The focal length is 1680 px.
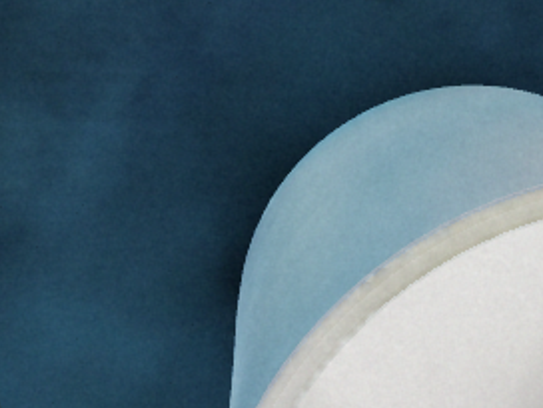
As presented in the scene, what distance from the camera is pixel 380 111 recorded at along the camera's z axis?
0.23 metres

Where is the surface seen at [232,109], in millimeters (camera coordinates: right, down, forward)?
(-6, -13, 238)

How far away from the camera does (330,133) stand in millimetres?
239

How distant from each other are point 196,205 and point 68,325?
0.084ft

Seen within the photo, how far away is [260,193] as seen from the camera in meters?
0.24

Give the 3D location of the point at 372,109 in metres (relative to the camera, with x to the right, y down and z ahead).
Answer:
(0.014, -0.013, 0.234)

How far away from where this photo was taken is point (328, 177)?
205 millimetres

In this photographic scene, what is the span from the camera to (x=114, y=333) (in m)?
0.24

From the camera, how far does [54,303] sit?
24.2cm

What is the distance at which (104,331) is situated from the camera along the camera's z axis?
0.798ft

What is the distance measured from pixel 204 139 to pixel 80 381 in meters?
0.04

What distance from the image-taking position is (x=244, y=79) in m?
0.24

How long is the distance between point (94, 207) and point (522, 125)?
7.7 centimetres

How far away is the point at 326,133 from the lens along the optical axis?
0.784ft

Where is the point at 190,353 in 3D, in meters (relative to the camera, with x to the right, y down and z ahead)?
(-0.012, 0.022, 0.245)
